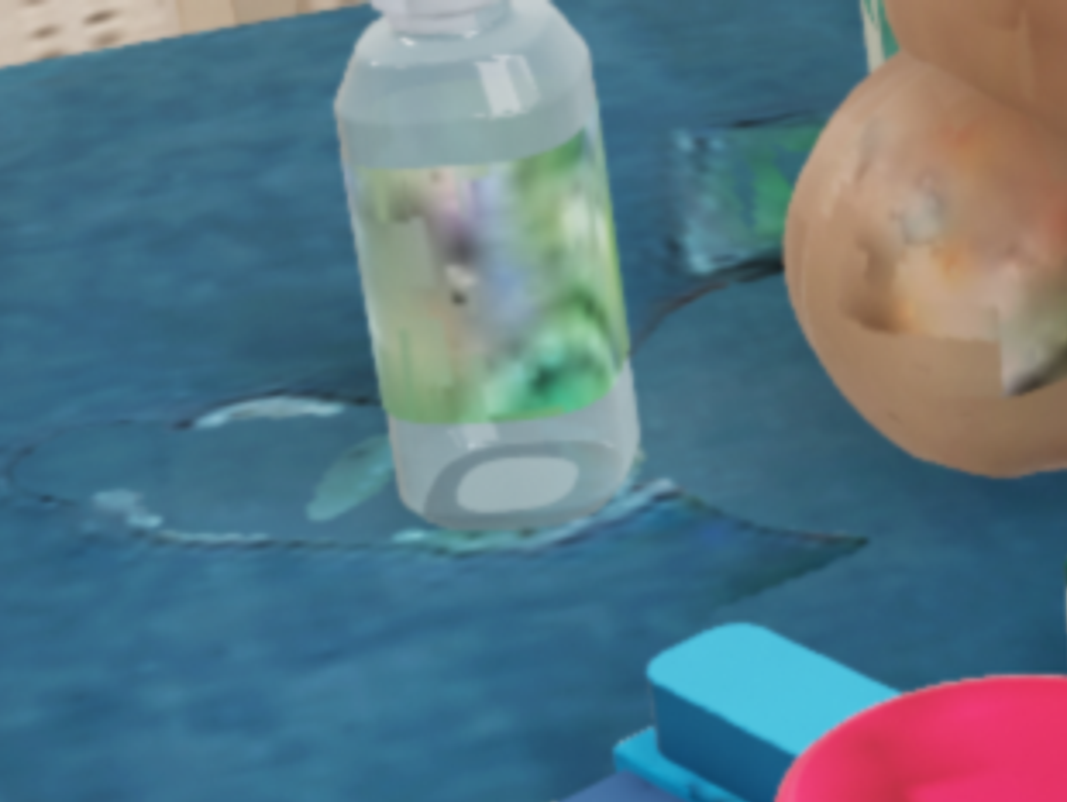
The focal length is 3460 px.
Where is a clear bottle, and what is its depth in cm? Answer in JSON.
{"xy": [462, 111], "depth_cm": 77.5}
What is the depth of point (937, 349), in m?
0.77
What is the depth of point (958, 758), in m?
0.24
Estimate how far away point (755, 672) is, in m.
0.62
